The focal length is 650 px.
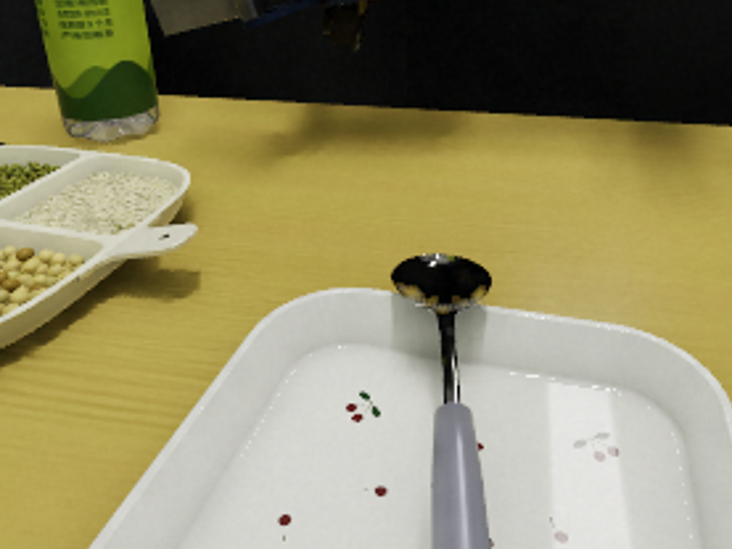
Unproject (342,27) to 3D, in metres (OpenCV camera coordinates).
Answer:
(-0.014, -0.158, 0.386)

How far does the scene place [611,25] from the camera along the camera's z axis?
839 millimetres

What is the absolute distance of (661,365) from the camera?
0.703ft

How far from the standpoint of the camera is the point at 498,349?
23.5 cm

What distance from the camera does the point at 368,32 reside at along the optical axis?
2.969ft

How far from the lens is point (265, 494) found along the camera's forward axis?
201 mm

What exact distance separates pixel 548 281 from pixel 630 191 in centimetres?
11.0

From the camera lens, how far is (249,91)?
96.1 cm

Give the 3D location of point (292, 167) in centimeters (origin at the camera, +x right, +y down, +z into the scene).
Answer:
(-4.4, -7.0, 39.9)

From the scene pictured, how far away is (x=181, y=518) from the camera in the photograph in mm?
190

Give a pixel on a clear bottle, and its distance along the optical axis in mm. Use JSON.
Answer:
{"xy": [72, 3], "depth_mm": 385}

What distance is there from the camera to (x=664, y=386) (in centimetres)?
21.4
